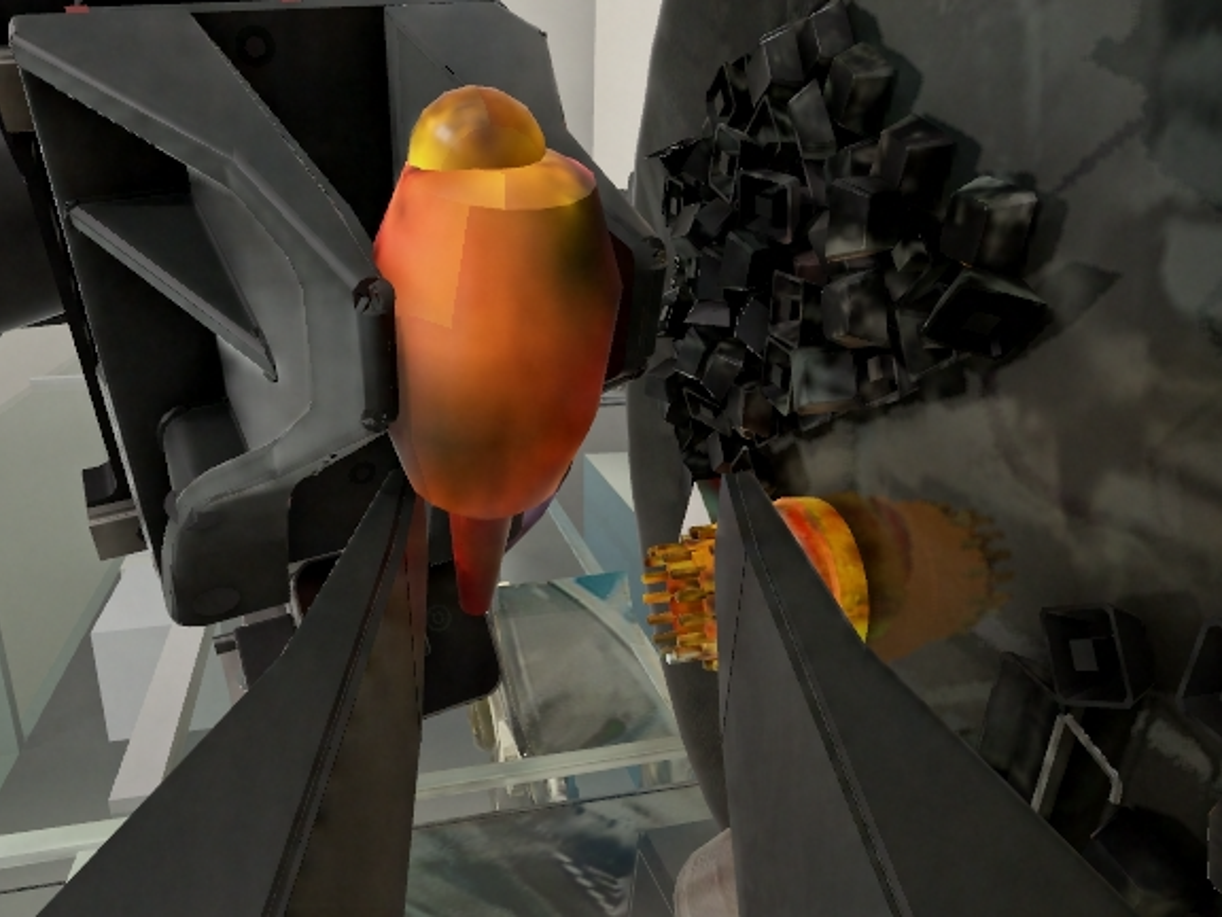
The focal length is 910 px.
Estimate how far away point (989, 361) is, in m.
0.194
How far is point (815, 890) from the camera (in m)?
0.065
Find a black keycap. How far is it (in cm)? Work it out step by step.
Location: (1106, 673)
Edge pixels: (1087, 602), (1109, 706)
Size in the image = √((1109 − 1087)² + (706 − 602)²) = 106 px
Physical size ≈ 1.8 cm
Depth = focal length × physical size ÷ size in the image = 910 × 1.8 ÷ 106 = 15.5 cm
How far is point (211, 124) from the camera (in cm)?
8.5
